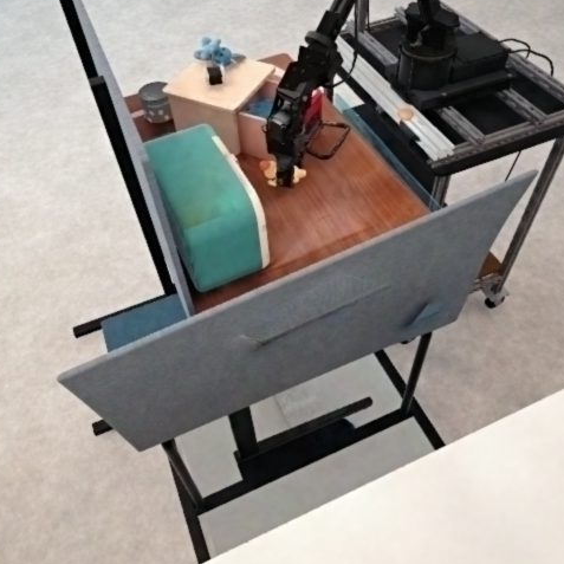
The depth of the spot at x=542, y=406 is 56 cm.
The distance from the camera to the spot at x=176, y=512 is 120 cm.
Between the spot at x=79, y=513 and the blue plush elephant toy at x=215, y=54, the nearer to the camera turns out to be the blue plush elephant toy at x=215, y=54.
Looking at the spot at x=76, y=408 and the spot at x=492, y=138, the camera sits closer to the spot at x=492, y=138.
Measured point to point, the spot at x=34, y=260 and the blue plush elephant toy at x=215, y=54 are 108 cm apart.
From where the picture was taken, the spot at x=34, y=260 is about 166 cm away.
